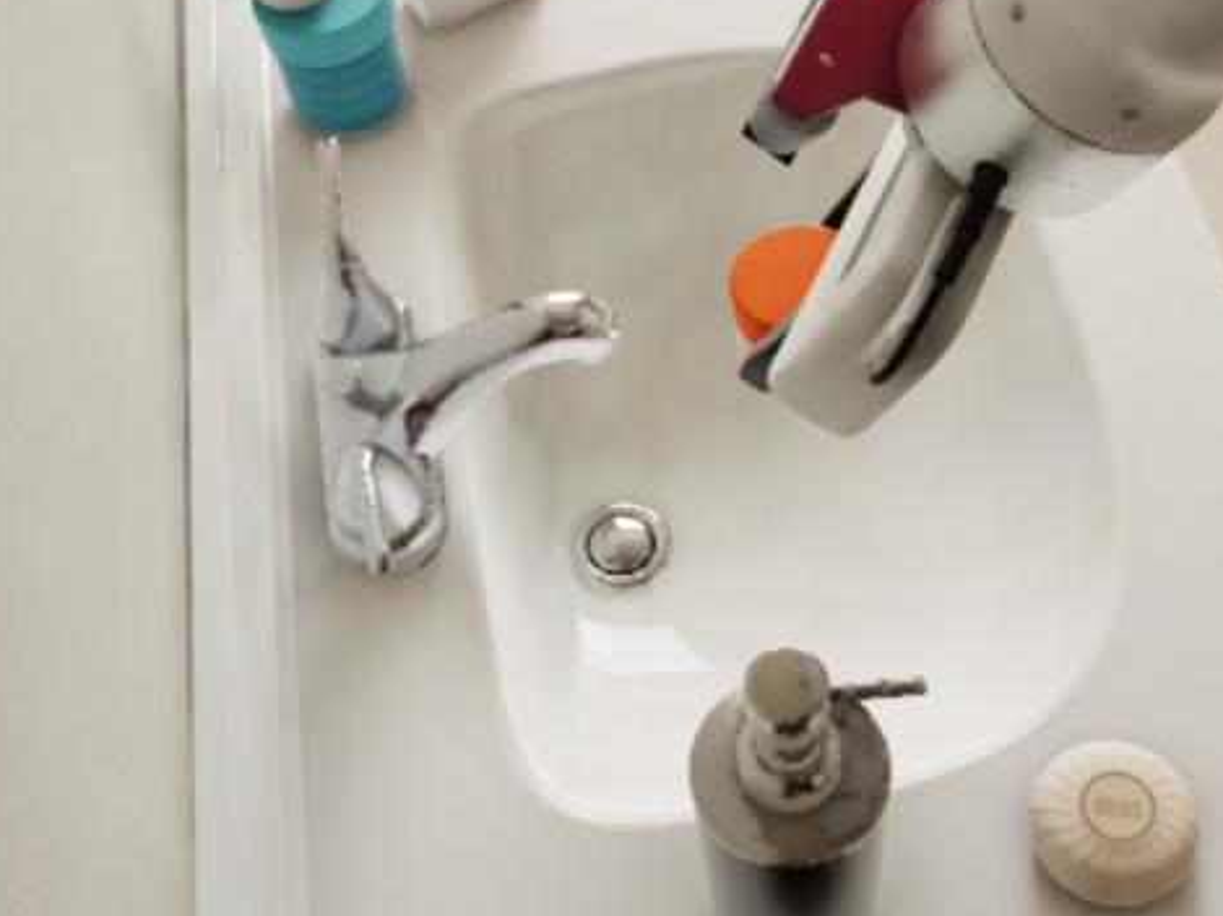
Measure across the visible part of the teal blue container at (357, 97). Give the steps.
Physical span ≈ 6.3 cm
Opposite edges: (290, 101), (408, 67)
Apparent span = √((408 − 290)² + (101 − 67)²) = 123 px
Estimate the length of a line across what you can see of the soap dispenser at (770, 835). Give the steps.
Physical span ≈ 6.5 cm
Opposite edges: (697, 829), (886, 845)
Apparent span = √((886 − 697)² + (845 − 829)²) = 190 px
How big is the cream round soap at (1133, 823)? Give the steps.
Physical span ≈ 6.3 cm
Opposite edges: (1027, 823), (1198, 823)
Apparent span = 1198 − 1027 = 171 px
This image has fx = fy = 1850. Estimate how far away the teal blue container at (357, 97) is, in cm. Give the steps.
Depth = focal length × physical span ÷ apparent span = 1850 × 6.3 ÷ 123 = 94.8 cm
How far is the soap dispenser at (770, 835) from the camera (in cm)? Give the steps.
Depth = focal length × physical span ÷ apparent span = 1850 × 6.5 ÷ 190 = 63.3 cm
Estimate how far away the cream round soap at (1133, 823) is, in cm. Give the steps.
Depth = focal length × physical span ÷ apparent span = 1850 × 6.3 ÷ 171 = 68.2 cm
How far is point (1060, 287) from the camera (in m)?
0.865
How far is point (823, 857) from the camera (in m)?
0.583
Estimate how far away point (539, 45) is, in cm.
97.9
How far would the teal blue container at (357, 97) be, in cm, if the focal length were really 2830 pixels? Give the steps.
Depth = focal length × physical span ÷ apparent span = 2830 × 6.3 ÷ 123 = 145.0 cm
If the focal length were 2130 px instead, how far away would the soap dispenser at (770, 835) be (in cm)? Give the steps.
Depth = focal length × physical span ÷ apparent span = 2130 × 6.5 ÷ 190 = 72.9 cm
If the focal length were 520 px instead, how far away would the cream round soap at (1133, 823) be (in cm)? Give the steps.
Depth = focal length × physical span ÷ apparent span = 520 × 6.3 ÷ 171 = 19.2 cm
